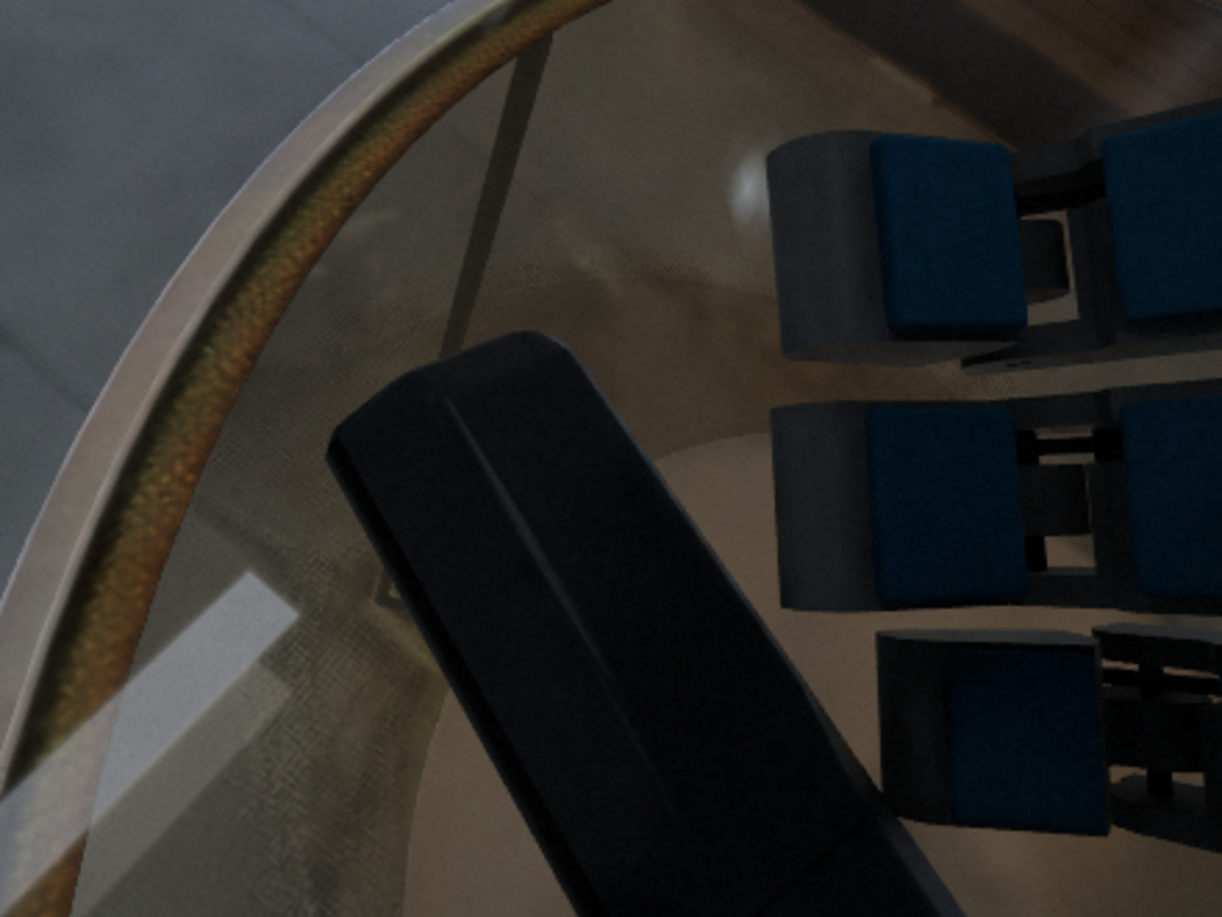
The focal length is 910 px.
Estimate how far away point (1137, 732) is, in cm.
12.4
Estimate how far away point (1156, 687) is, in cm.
12.5
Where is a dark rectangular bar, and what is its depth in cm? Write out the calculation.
Position in the image: (515, 440)
Opposite edges: (503, 781), (754, 608)
Size in pixels = sqrt((754 - 503)^2 + (781 - 608)^2) = 305 px
Physical size ≈ 4.0 cm
Distance = focal length * physical size / size in pixels = 910 * 4.0 / 305 = 11.9 cm
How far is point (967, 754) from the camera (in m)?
0.121
